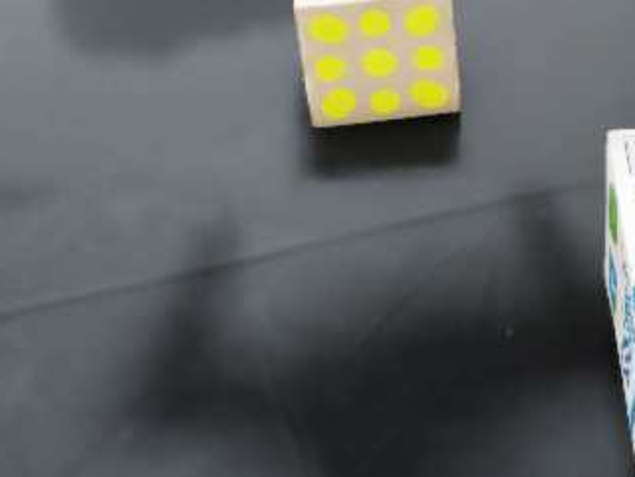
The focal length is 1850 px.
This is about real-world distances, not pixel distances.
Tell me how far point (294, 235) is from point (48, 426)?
0.376 ft

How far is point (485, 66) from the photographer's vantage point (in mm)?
720

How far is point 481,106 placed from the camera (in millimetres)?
701

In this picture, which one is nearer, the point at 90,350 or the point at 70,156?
the point at 90,350

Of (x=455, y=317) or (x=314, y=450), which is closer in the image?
(x=314, y=450)

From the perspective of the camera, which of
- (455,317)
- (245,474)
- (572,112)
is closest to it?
(245,474)

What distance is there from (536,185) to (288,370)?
0.400 ft

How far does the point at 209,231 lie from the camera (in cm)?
66.4

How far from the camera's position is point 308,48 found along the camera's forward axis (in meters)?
0.676

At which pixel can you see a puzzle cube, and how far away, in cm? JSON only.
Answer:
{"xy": [389, 60], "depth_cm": 68.0}

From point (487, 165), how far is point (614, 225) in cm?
10.4

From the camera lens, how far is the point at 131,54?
748mm

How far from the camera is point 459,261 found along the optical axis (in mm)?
639

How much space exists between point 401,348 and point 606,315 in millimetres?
69

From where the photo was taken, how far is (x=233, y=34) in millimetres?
752

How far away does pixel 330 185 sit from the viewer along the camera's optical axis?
67.6cm

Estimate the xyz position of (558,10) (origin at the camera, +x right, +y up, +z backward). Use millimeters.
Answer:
(97, 92, -742)

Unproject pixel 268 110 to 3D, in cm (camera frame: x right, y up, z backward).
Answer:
(-1.9, 4.9, -71.3)
